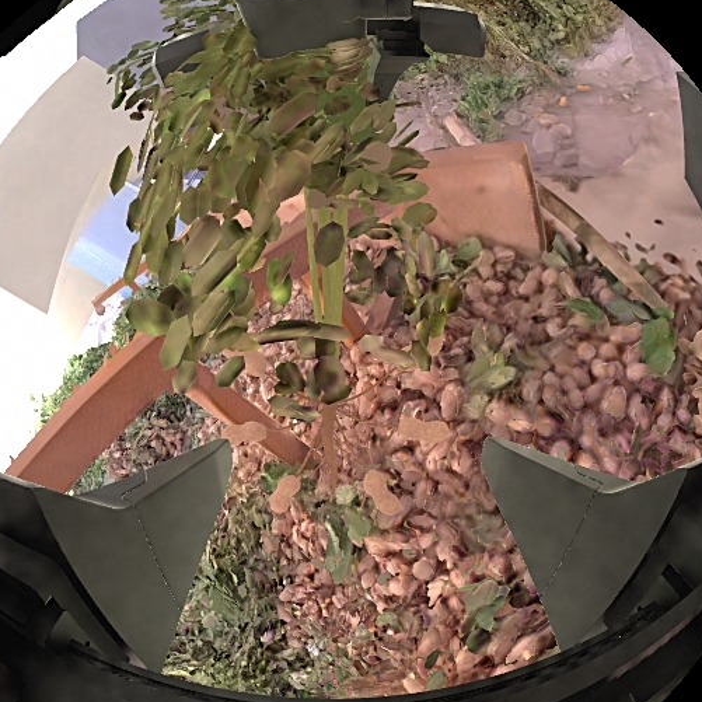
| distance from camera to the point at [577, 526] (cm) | 5.6 |
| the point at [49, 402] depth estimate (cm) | 103.4 |
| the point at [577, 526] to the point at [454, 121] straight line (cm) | 61.2 |
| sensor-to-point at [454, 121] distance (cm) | 45.5 |
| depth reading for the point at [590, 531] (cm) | 5.2 |
